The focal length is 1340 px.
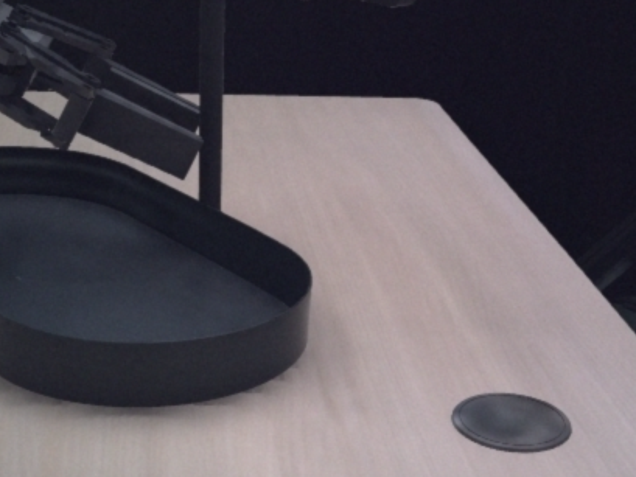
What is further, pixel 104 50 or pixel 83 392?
pixel 104 50

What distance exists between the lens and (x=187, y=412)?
22.25 inches

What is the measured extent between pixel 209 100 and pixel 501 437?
253 mm

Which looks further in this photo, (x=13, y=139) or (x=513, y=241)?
(x=13, y=139)

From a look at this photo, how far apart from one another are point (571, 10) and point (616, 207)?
0.375 meters

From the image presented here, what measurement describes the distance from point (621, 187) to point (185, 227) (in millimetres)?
1613

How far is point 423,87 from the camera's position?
2.022 m

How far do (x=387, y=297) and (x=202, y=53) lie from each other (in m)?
0.159

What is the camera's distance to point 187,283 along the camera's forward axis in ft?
2.273

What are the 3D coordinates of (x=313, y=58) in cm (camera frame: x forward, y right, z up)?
(199.6, -0.7, 26.9)

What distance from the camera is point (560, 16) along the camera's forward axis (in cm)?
203.5

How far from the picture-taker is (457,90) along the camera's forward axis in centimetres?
201.3

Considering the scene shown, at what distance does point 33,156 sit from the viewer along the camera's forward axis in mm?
804

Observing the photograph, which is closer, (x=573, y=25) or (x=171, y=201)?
(x=171, y=201)

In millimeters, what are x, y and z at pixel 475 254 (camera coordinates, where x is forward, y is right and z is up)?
(760, 89, -9)

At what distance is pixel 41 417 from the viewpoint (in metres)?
0.555

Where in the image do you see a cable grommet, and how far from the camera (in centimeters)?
[482,426], 56.1 centimeters

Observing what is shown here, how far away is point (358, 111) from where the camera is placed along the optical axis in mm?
1043

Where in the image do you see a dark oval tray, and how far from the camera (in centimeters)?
(20, 285), 68.0 centimeters
